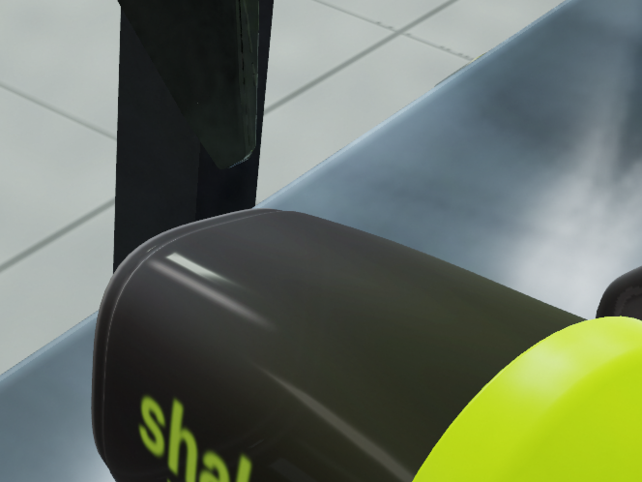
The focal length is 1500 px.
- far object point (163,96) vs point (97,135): Point (97,135)
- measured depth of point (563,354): 235 millimetres
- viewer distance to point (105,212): 1989 millimetres
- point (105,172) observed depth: 2071 millimetres
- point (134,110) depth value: 739 millimetres
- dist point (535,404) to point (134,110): 534 millimetres
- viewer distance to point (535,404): 228 millimetres
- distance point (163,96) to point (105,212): 1283 millimetres
